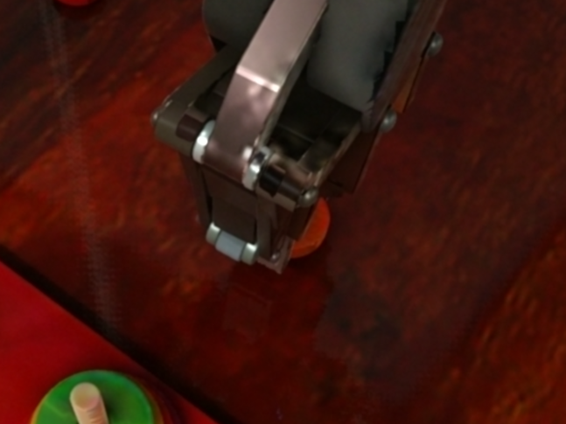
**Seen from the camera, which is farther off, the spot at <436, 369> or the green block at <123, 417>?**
spot at <436, 369>

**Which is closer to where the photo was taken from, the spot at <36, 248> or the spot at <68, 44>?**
spot at <36, 248>

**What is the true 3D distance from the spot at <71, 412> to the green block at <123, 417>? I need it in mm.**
15

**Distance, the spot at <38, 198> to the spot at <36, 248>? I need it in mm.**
23

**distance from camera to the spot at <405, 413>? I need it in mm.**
286

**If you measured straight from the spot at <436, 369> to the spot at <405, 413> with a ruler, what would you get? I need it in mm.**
22

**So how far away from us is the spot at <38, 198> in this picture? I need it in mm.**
313

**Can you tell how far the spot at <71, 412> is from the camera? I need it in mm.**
227

